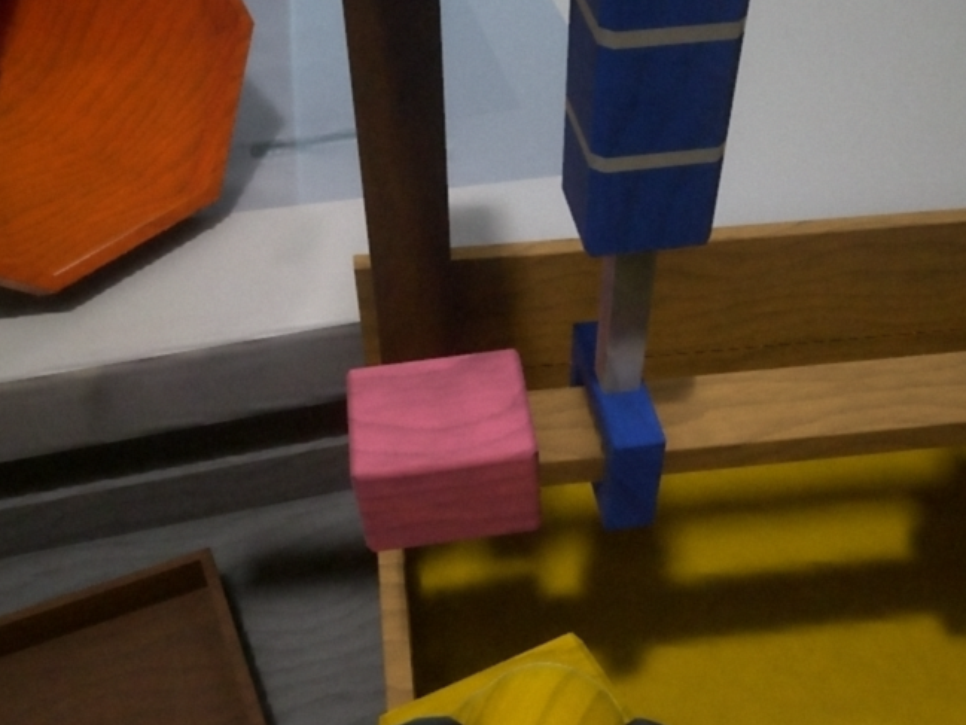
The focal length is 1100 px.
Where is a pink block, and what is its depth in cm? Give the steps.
Pixel: (441, 445)
Endpoints: (350, 462), (535, 437)
Size in the image = √((535 - 350)² + (462 - 437)²) = 187 px
True size ≈ 2.8 cm
Distance from the camera = focal length × true size / size in the image = 1100 × 2.8 / 187 = 16.5 cm
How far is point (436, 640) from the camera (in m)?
0.251
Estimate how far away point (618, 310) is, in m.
0.156
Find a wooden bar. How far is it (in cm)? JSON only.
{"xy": [722, 422], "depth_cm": 17.5}
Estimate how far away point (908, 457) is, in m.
0.291
